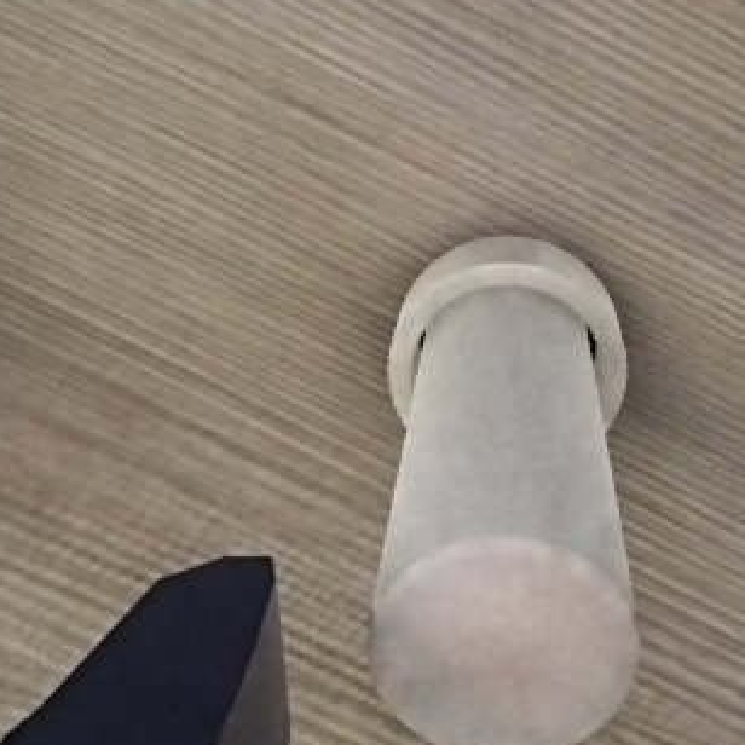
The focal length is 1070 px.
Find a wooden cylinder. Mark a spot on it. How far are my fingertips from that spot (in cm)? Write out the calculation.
Where the fingertips would meet: at (532, 638), depth ≈ 11.5 cm
Wooden cylinder: at (555, 615), depth ≈ 11.1 cm
Ahead = object depth - fingertip depth = 11.1 - 11.5 = -0.4 cm
Right of the fingertips ≈ 0.2 cm
Down from the fingertips ≈ -0.4 cm
Straight-line distance = sqrt(ahead^2 + right^2 + down^2) = sqrt((-0.4)^2 + 0.2^2 + (-0.4)^2) = 0.6 cm
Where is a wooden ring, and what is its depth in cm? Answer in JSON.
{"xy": [501, 260], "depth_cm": 17.7}
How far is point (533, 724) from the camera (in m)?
0.116
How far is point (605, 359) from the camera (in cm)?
18.1
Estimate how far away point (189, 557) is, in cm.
21.7
